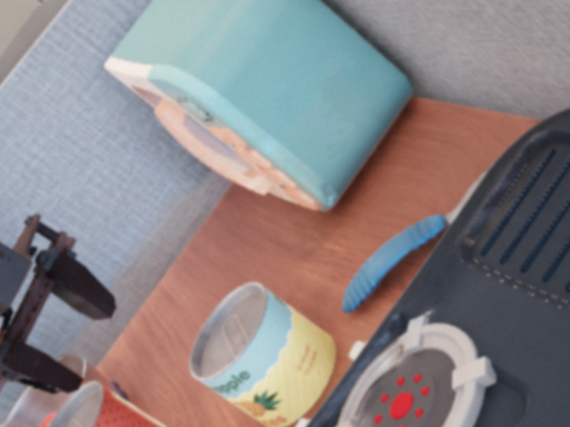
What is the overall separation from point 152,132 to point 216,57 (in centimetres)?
26.9

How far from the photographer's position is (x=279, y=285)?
727 mm

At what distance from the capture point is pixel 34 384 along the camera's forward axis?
0.592 metres

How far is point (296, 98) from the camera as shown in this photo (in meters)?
0.678

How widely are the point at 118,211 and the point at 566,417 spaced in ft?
1.981

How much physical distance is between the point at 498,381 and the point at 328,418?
10.3 centimetres

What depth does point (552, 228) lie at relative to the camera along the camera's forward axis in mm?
465

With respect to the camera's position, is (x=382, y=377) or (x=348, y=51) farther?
(x=348, y=51)

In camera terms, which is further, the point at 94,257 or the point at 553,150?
the point at 94,257

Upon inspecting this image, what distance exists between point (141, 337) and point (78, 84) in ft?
0.713

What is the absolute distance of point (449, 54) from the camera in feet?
2.081

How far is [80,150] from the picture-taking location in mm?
909

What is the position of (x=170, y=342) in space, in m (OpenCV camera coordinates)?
(-0.086, 0.097, 0.809)

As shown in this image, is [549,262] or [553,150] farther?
[553,150]

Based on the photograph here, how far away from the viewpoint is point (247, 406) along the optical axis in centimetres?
60.7

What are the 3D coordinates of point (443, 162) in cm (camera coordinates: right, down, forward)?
(9.6, -3.1, 65.7)

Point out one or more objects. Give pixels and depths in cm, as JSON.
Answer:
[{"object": "teal toy microwave", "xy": [299, 140], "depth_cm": 68.3}, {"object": "spoon", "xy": [420, 233], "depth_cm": 60.1}, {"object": "dark blue toy stove", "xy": [509, 338], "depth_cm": 43.9}]

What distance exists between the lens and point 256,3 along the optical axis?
66.4 cm
